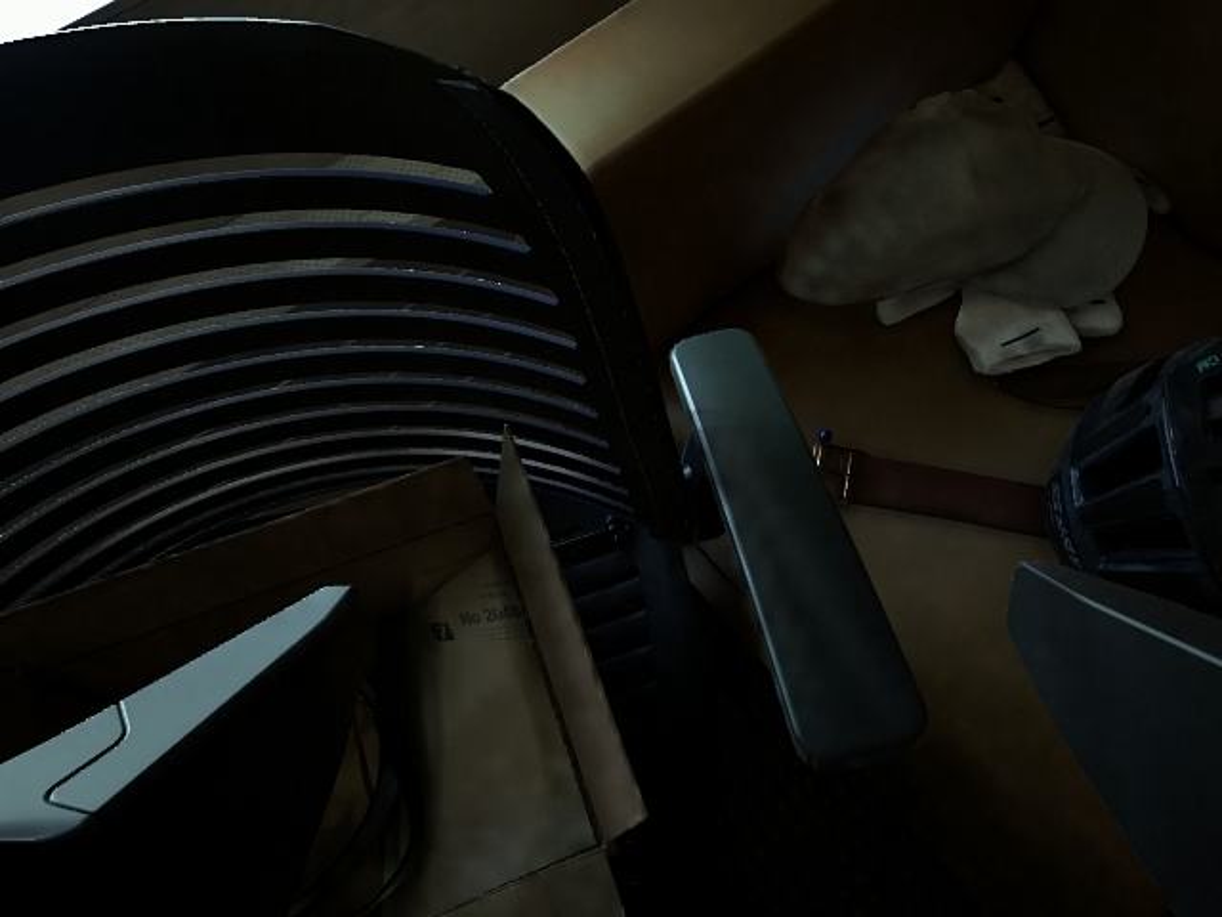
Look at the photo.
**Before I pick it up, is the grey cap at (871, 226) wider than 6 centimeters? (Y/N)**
Y

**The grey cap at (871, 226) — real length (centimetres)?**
28.2 centimeters

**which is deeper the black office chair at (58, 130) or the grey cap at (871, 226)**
The grey cap

